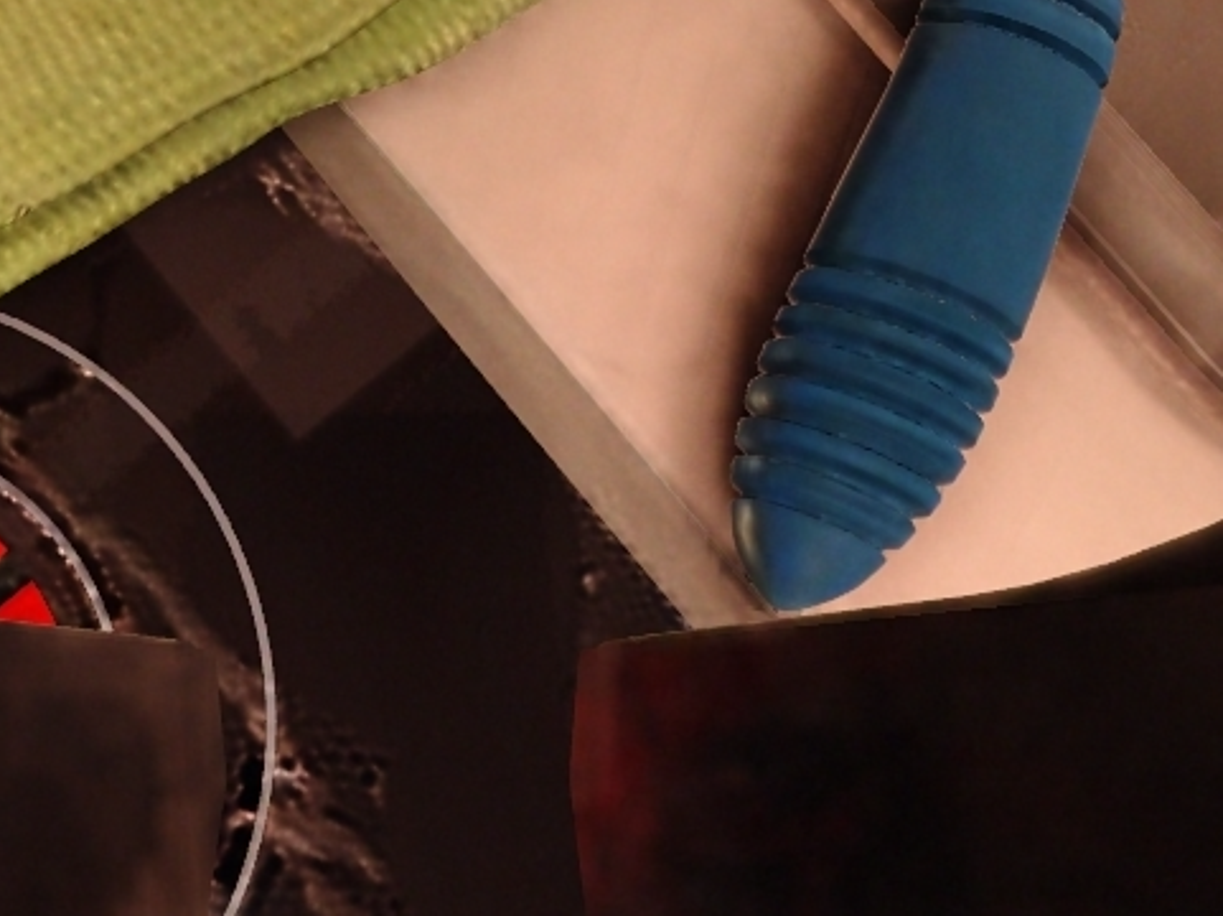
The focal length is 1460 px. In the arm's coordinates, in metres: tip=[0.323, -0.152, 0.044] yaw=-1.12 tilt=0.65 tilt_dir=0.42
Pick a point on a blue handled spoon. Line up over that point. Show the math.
Blue handled spoon: at (1010, 148)
Going straight down, the gripper lands at: (390, 650)
Offset right in the image ≈ 0.061 m
Offset up in the image ≈ 0.050 m
Image right, in the arm's axes = (cos(yaw), sin(yaw)) = (cos(-1.12), sin(-1.12)) = (0.436, -0.900)
Image up, in the arm's axes = (-sin(yaw), cos(yaw)) = (0.900, 0.436)
Move = offset right × image right + offset up × image up = 0.061 × (0.436, -0.900) + 0.050 × (0.900, 0.436) = (0.072, -0.033) m
Target = tip + move = (0.323, -0.152) + (0.072, -0.033) = (0.395, -0.185) m
Length of the move = √(0.072² + (-0.033)²) = 0.079 m
Lined up before moving (within 0.02 m)? 0.079 ≥ 0.02, so no
